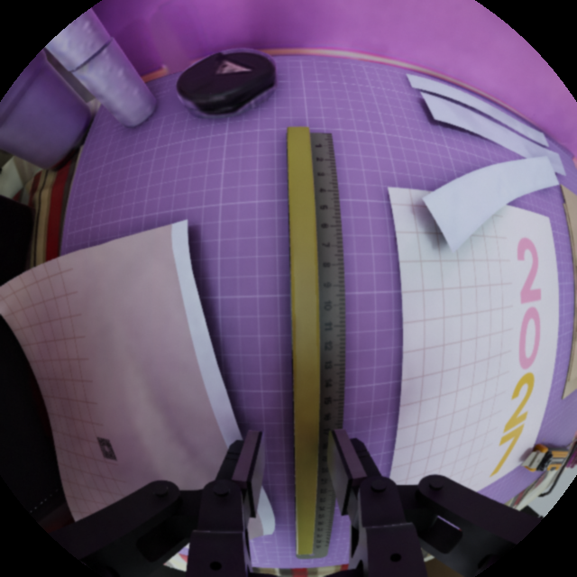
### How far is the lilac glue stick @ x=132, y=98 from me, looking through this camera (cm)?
Roughly 10 centimetres.

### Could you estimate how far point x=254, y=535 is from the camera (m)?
It's about 0.11 metres away.

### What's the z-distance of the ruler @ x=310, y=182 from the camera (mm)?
Depth: 108 millimetres.

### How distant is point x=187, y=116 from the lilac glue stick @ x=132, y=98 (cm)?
I'd say 4 centimetres.

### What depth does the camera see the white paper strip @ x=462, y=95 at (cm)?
About 12 centimetres from the camera.

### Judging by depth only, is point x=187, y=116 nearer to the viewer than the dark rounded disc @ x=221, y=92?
no

